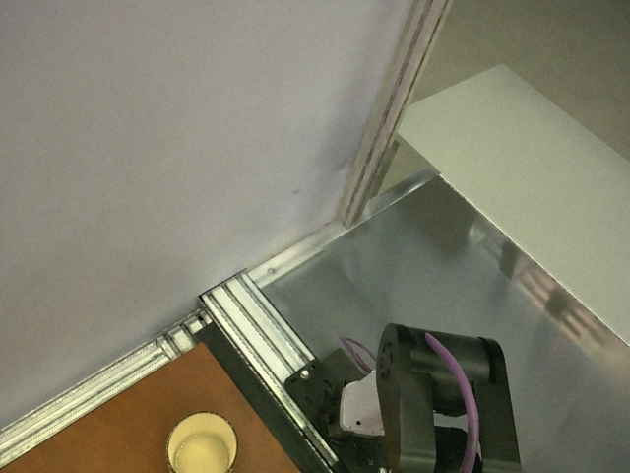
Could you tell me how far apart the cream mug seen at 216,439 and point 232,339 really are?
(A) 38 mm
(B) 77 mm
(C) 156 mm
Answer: C
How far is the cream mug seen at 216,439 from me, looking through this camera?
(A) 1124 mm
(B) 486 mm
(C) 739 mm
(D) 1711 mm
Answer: C
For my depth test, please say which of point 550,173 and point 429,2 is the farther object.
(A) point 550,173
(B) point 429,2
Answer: A
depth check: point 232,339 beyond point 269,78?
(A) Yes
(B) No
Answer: A
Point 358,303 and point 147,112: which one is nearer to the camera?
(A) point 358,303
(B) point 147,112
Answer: B
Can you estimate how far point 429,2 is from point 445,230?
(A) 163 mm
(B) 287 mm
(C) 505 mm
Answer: C
